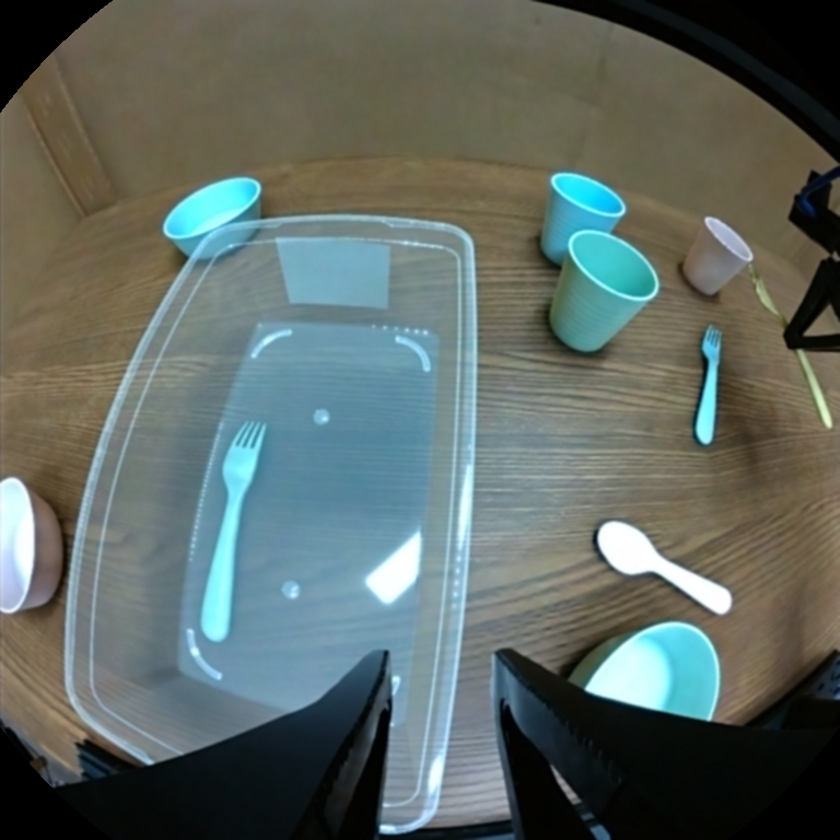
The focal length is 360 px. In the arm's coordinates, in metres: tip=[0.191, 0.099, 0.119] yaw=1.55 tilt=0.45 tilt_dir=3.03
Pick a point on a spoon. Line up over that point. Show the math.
Spoon: pixel (627, 552)
Going straight down, the gripper lands at: (420, 616)
Error right in the image ≈ 0.148 m
Error up in the image ≈ 0.028 m
Image right, in the arm's axes = (cos(yaw), sin(yaw)) = (cos(1.55), sin(1.55)) = (0.021, 1.000)
Image up, in the arm's axes = (-sin(yaw), cos(yaw)) = (-1.000, 0.021)
Move = error right × image right + error up × image up = 0.148 × (0.021, 1.000) + 0.028 × (-1.000, 0.021) = (-0.025, 0.149) m
New position = tip + move = (0.191, 0.099) + (-0.025, 0.149) = (0.166, 0.248) m
Distance to move = √((-0.025)² + 0.149²) = 0.151 m
Lined up to begin with (within 0.02 m)? 0.151 ≥ 0.02, so no
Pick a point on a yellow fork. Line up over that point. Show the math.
Yellow fork: pixel (818, 397)
Going straight down, the gripper lands at: (420, 616)
Error right in the image ≈ 0.307 m
Error up in the image ≈ 0.104 m
Image right, in the arm's axes = (cos(yaw), sin(yaw)) = (cos(1.55), sin(1.55)) = (0.021, 1.000)
Image up, in the arm's axes = (-sin(yaw), cos(yaw)) = (-1.000, 0.021)
Move = error right × image right + error up × image up = 0.307 × (0.021, 1.000) + 0.104 × (-1.000, 0.021) = (-0.098, 0.309) m
New position = tip + move = (0.191, 0.099) + (-0.098, 0.309) = (0.093, 0.408) m
Distance to move = √((-0.098)² + 0.309²) = 0.324 m
Lined up to begin with (within 0.02 m)? 0.324 ≥ 0.02, so no
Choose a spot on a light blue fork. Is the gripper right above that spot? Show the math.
Light blue fork: pixel (707, 426)
Going straight down, the gripper lands at: (420, 616)
Error right in the image ≈ 0.263 m
Error up in the image ≈ 0.126 m
Image right, in the arm's axes = (cos(yaw), sin(yaw)) = (cos(1.55), sin(1.55)) = (0.021, 1.000)
Image up, in the arm's axes = (-sin(yaw), cos(yaw)) = (-1.000, 0.021)
Move = error right × image right + error up × image up = 0.263 × (0.021, 1.000) + 0.126 × (-1.000, 0.021) = (-0.120, 0.266) m
New position = tip + move = (0.191, 0.099) + (-0.120, 0.266) = (0.071, 0.365) m
Distance to move = √((-0.120)² + 0.266²) = 0.292 m
Lined up (within 0.02 m)? 0.292 ≥ 0.02, so no
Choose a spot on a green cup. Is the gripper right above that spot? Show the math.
Green cup: pixel (582, 304)
Going straight down, the gripper lands at: (420, 616)
Error right in the image ≈ 0.118 m
Error up in the image ≈ 0.200 m
Image right, in the arm's axes = (cos(yaw), sin(yaw)) = (cos(1.55), sin(1.55)) = (0.021, 1.000)
Image up, in the arm's axes = (-sin(yaw), cos(yaw)) = (-1.000, 0.021)
Move = error right × image right + error up × image up = 0.118 × (0.021, 1.000) + 0.200 × (-1.000, 0.021) = (-0.198, 0.122) m
New position = tip + move = (0.191, 0.099) + (-0.198, 0.122) = (-0.007, 0.221) m
Distance to move = √((-0.198)² + 0.122²) = 0.233 m
Lined up (within 0.02 m)? 0.233 ≥ 0.02, so no
